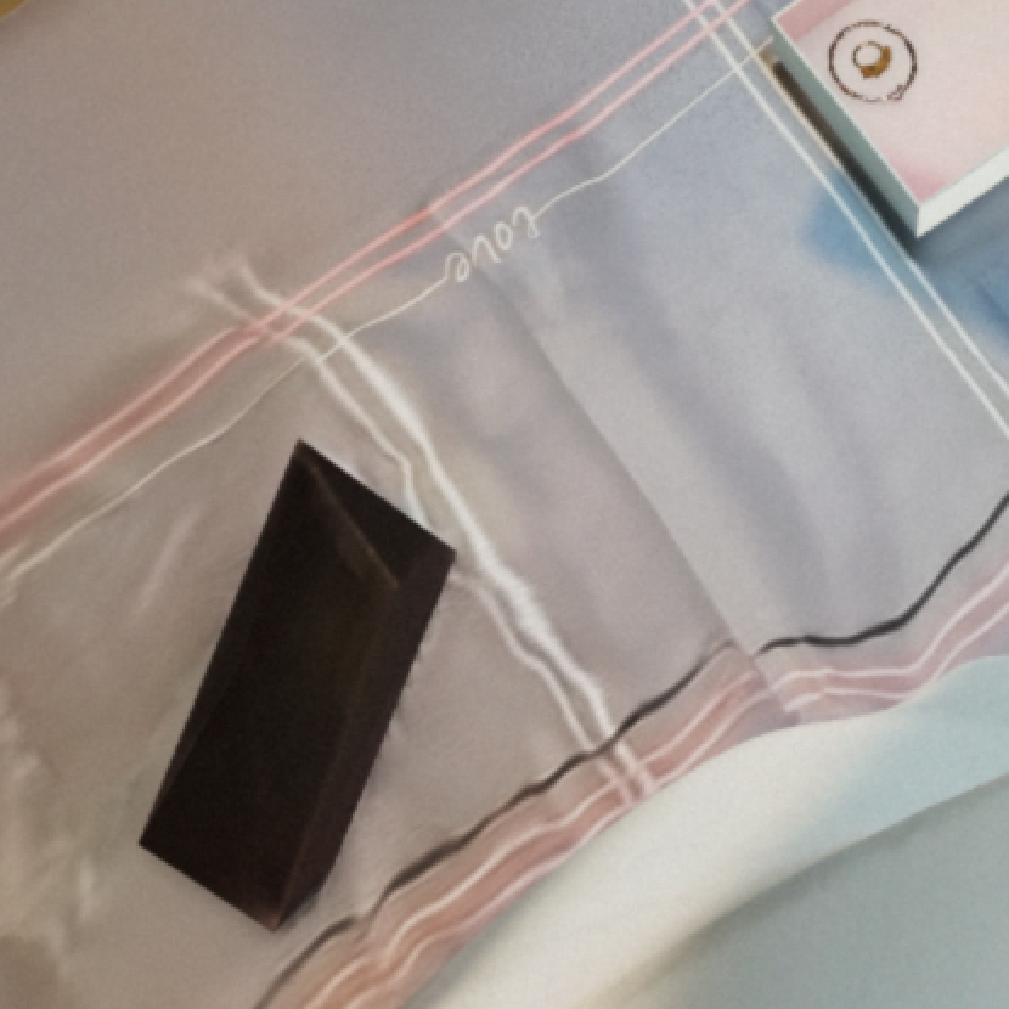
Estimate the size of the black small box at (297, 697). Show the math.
Physical span ~ 23.4 cm
Edge pixels: (219, 896), (378, 493)
Apparent span = sqrt((378 - 219)**2 + (896 - 493)**2) = 433 px
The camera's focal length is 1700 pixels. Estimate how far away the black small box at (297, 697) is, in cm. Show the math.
Distance from the camera = focal length * physical span / apparent span = 1700 * 23.4 / 433 = 91.9 cm
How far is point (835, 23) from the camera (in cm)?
106.8
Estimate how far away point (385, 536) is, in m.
0.968
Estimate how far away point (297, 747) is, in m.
0.930
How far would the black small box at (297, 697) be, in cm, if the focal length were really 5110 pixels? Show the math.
Distance from the camera = focal length * physical span / apparent span = 5110 * 23.4 / 433 = 276.2 cm
